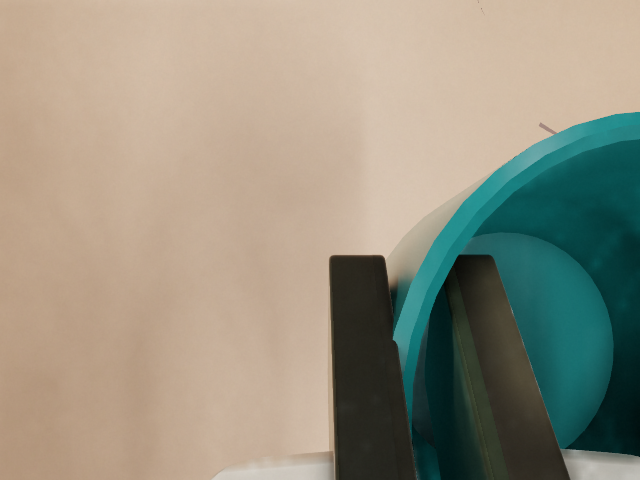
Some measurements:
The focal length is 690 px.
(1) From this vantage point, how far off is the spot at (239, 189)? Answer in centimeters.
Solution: 23 cm
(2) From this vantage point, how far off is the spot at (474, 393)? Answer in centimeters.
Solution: 6 cm
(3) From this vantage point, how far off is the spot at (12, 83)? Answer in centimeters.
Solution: 22 cm
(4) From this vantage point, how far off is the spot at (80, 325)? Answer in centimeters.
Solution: 22 cm
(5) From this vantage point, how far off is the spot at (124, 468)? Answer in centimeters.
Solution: 22 cm
